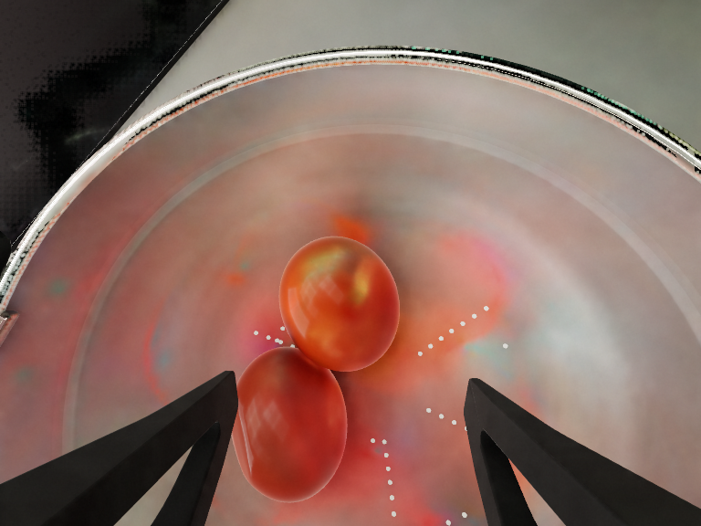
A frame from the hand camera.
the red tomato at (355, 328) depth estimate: 15 centimetres
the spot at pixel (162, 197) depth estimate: 13 centimetres
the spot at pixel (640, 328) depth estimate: 13 centimetres
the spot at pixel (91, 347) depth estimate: 14 centimetres
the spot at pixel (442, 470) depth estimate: 19 centimetres
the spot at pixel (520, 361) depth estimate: 18 centimetres
